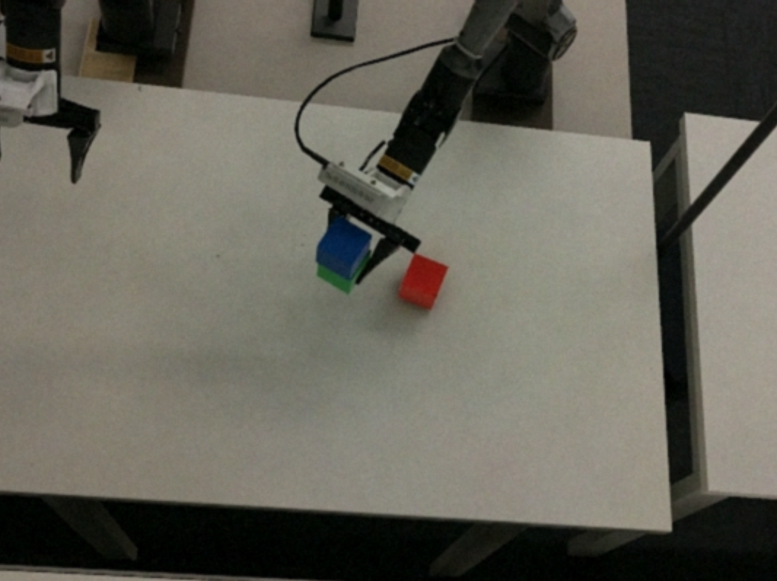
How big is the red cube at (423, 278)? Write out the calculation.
Real span ≈ 6.7 cm
Edge pixels: (414, 302), (431, 259)
Apparent span = √((431 - 414)² + (302 - 259)²) = 46 px
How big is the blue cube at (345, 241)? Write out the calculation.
Real span ≈ 6.9 cm
Edge pixels: (329, 270), (356, 225)
Apparent span = √((356 - 329)² + (270 - 225)²) = 52 px
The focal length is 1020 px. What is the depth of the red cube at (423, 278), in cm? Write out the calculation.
Distance = focal length · real span / apparent span = 1020 · 6.7 / 46 = 148.6 cm
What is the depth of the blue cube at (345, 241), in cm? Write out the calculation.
Distance = focal length · real span / apparent span = 1020 · 6.9 / 52 = 135.3 cm
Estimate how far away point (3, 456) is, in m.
1.255
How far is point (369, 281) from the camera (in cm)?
142.0
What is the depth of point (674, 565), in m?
2.087
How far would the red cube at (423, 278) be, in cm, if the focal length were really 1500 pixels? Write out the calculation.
Distance = focal length · real span / apparent span = 1500 · 6.7 / 46 = 218.5 cm
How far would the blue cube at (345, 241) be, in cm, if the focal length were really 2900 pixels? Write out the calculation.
Distance = focal length · real span / apparent span = 2900 · 6.9 / 52 = 384.8 cm
